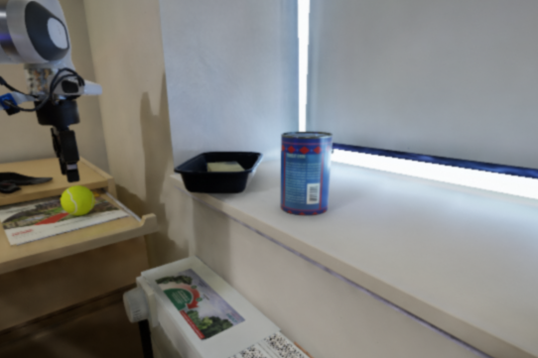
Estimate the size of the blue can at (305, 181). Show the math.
True size ~ 13.0 cm
Edge pixels: (305, 215), (306, 131)
Size in pixels = sqrt((306 - 305)**2 + (215 - 131)**2) = 84 px
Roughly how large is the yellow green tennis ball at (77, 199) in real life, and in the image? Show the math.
True size ~ 6.5 cm
Edge pixels: (77, 185), (77, 214)
Size in pixels = 214 - 185 = 29 px
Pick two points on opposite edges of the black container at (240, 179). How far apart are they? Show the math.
True size ~ 15.5 cm
Edge pixels: (174, 172), (254, 172)
Size in pixels = 254 - 174 = 80 px
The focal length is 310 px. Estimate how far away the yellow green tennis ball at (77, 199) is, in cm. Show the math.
Distance from the camera = focal length * true size / size in pixels = 310 * 6.5 / 29 = 69.5 cm
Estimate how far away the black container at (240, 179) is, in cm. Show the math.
Distance from the camera = focal length * true size / size in pixels = 310 * 15.5 / 80 = 60.1 cm
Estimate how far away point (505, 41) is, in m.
0.50
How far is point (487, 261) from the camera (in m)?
0.33
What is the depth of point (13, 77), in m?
1.13
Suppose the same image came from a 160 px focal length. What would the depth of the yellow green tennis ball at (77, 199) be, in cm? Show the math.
Distance from the camera = focal length * true size / size in pixels = 160 * 6.5 / 29 = 35.9 cm
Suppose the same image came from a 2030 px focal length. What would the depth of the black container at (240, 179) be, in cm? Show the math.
Distance from the camera = focal length * true size / size in pixels = 2030 * 15.5 / 80 = 393.3 cm
